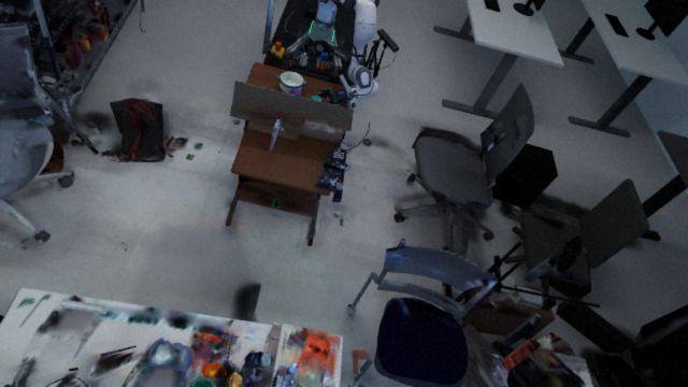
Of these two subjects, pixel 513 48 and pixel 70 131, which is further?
pixel 513 48

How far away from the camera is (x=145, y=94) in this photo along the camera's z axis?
3262 millimetres

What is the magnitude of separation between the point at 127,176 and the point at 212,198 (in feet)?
1.727

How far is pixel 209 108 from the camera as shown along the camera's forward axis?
3.335 metres

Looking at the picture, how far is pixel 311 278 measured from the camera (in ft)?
8.789

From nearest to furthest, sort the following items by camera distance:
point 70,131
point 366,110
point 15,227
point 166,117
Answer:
1. point 15,227
2. point 70,131
3. point 166,117
4. point 366,110

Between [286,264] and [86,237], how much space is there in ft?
3.631

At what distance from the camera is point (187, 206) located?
2.771 m

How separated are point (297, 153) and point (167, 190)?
971mm

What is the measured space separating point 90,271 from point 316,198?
1334mm

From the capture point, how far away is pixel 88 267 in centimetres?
239.4

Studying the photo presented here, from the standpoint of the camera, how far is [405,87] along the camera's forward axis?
411.5 centimetres

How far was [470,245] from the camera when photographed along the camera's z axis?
3147 mm

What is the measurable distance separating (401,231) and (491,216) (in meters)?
0.777

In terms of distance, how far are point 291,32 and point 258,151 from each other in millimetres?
1030

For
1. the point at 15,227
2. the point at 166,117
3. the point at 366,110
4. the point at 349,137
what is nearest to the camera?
the point at 15,227

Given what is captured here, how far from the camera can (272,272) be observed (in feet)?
8.667

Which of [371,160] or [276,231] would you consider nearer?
[276,231]

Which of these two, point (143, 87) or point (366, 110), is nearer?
point (143, 87)

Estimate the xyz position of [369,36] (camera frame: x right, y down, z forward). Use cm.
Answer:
(13.0, -81.1, 233.7)

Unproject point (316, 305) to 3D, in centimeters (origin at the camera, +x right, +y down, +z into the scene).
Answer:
(-15.6, 63.9, 258.2)

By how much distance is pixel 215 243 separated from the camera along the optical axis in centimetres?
266.5

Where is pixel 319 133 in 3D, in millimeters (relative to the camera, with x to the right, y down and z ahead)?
(-131, -322, 2452)
